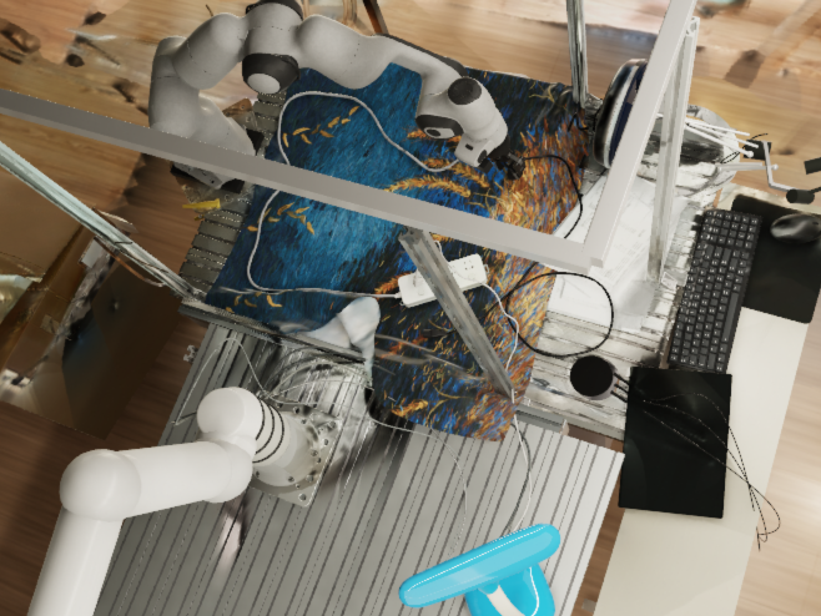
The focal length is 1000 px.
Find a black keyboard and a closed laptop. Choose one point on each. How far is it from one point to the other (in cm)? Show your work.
Black keyboard: pixel (700, 349), depth ≈ 223.5 cm
Closed laptop: pixel (660, 464), depth ≈ 218.2 cm
Gap across the image ≈ 27.1 cm
Depth gap = 223.5 - 218.2 = 5.3 cm
Distance = √(gap across the image² + depth gap²) = √(27.1² + 5.3²) = 27.6 cm
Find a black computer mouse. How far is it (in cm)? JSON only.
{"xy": [806, 228], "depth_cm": 224.0}
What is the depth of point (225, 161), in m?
1.398
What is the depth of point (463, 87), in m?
2.129
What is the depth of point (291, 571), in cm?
223.8
